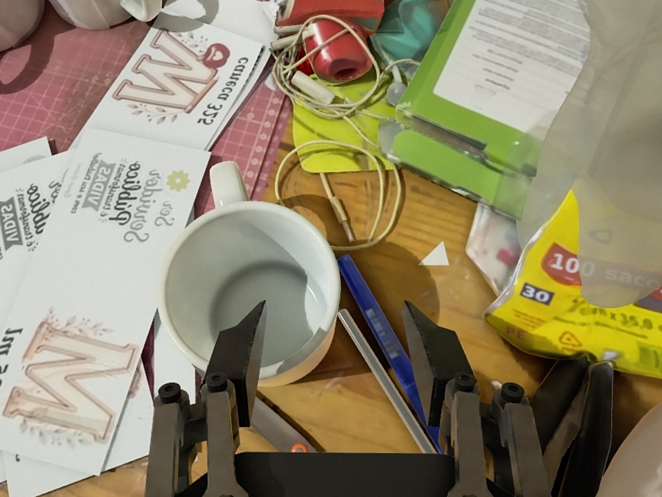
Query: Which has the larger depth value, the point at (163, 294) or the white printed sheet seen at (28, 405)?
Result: the white printed sheet seen at (28, 405)
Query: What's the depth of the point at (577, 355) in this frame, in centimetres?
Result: 29.0 centimetres
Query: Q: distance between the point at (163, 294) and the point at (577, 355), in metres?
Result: 0.241 metres
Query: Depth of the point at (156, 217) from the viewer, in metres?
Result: 0.315 metres
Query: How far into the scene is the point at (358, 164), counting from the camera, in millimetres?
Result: 339 millimetres
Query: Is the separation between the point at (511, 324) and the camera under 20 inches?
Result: yes
